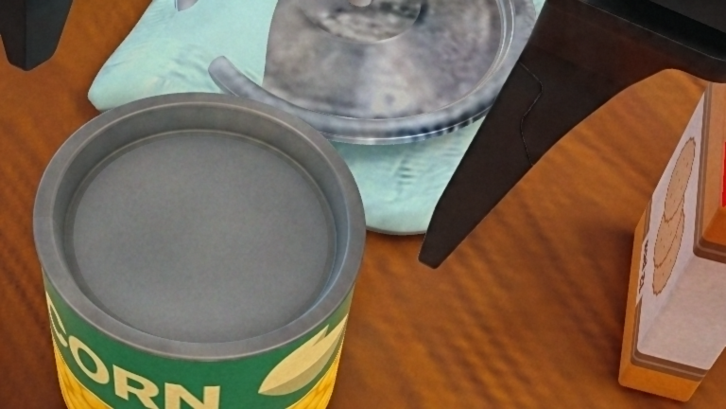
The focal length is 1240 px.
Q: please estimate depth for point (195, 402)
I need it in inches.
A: 9.4 inches
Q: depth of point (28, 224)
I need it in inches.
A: 12.0 inches
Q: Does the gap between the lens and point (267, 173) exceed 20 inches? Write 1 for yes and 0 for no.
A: 0
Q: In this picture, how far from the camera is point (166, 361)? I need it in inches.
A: 8.9 inches
